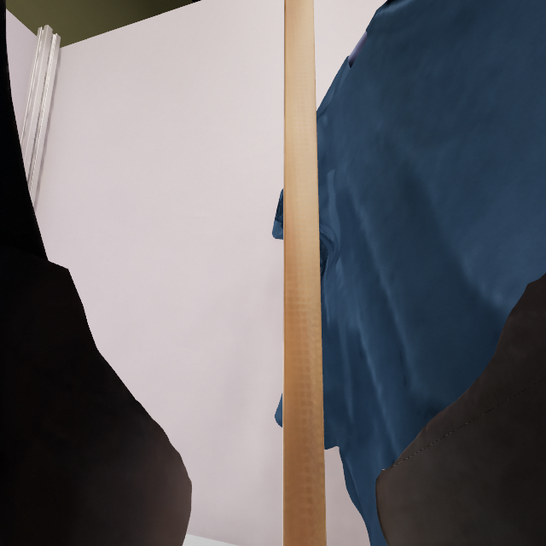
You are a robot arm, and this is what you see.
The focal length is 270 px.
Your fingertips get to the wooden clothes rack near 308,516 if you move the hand 0.9 centimeters right, 2.5 centimeters down and 1.7 centimeters forward.
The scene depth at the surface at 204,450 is 39.3 centimeters.
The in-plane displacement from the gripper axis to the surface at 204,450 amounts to 10.2 centimeters left and 14.8 centimeters down.
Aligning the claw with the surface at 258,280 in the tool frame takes 2.6 centimeters left and 9.5 centimeters up.
